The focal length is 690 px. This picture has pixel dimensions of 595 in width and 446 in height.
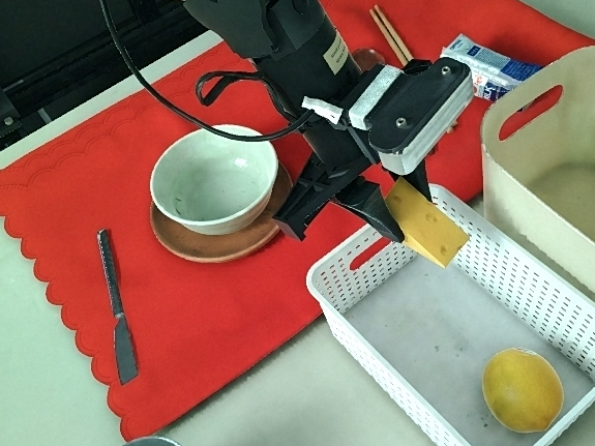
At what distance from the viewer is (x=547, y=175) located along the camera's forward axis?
0.68m

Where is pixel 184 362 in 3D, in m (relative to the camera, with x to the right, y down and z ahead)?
(-0.100, 0.124, 0.611)

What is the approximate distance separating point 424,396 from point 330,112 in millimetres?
270

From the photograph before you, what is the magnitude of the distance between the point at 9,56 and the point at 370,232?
648 mm

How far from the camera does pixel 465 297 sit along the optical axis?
24.09 inches

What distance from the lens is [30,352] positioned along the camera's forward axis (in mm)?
658

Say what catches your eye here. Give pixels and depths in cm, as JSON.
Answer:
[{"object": "light green bowl", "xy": [199, 200], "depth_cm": 71.6}, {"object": "white basket", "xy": [434, 323], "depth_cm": 60.2}, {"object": "yellow lemon", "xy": [523, 402], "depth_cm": 49.9}, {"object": "table knife", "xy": [123, 340], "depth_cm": 63.9}, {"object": "yellow cheese block", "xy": [403, 203], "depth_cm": 51.4}]

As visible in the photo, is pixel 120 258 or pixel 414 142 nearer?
pixel 414 142

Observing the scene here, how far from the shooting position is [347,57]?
437mm

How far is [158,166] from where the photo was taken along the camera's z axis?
695 millimetres

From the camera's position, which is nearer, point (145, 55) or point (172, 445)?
point (172, 445)

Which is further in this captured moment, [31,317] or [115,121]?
[115,121]

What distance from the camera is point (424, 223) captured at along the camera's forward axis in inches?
20.28

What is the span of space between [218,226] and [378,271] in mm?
155

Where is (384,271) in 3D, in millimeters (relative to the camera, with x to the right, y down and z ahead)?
(79, 44, 625)

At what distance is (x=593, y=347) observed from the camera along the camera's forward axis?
523 mm

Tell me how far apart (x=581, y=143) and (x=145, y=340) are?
1.492 ft

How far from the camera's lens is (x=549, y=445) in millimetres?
528
